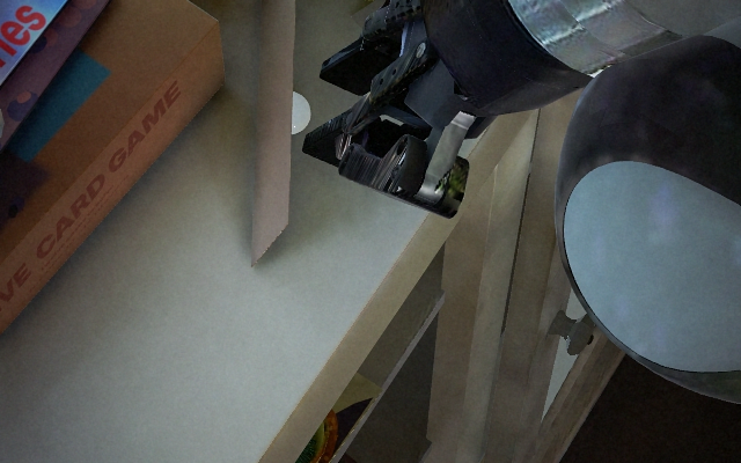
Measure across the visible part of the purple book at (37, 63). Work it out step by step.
Physical size ≈ 1.5 cm
Opposite edges: (27, 56), (56, 77)
Size in pixels = √((56 − 27)² + (77 − 56)²) = 36 px
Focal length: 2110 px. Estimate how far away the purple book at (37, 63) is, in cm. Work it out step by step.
Distance from the camera = focal length × physical size / size in pixels = 2110 × 1.5 / 36 = 87.9 cm
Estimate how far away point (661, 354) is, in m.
0.575
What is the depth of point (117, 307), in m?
0.866
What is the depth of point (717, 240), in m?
0.543
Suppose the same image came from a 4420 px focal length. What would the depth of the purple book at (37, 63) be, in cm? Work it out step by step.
Distance from the camera = focal length × physical size / size in pixels = 4420 × 1.5 / 36 = 184.2 cm
